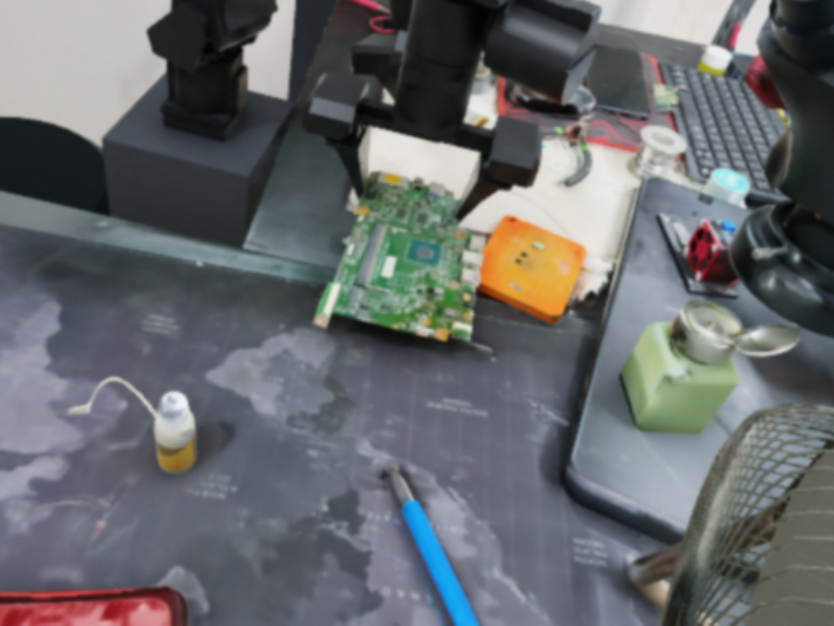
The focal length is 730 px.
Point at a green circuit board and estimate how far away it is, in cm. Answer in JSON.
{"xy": [385, 284], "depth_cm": 55.3}
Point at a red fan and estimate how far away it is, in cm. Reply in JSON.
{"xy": [694, 240], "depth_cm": 64.7}
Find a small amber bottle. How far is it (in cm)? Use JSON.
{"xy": [177, 458], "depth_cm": 42.9}
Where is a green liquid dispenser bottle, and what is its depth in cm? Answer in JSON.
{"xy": [668, 397], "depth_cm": 47.8}
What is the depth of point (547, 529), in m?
0.458
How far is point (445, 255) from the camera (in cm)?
59.0
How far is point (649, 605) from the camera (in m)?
0.434
